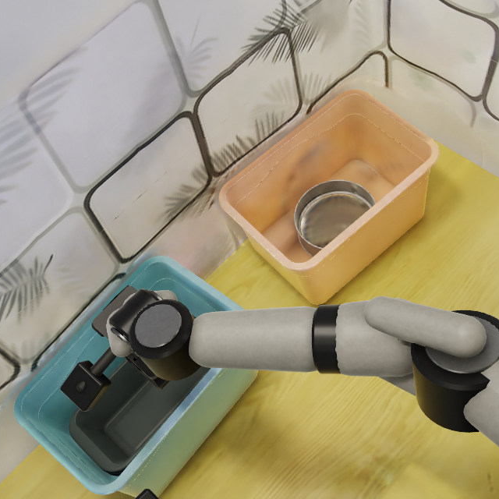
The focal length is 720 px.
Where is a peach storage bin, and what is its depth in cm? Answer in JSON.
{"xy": [398, 182], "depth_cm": 129.6}
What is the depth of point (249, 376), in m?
1.145
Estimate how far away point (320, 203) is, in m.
1.310
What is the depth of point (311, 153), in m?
1.259
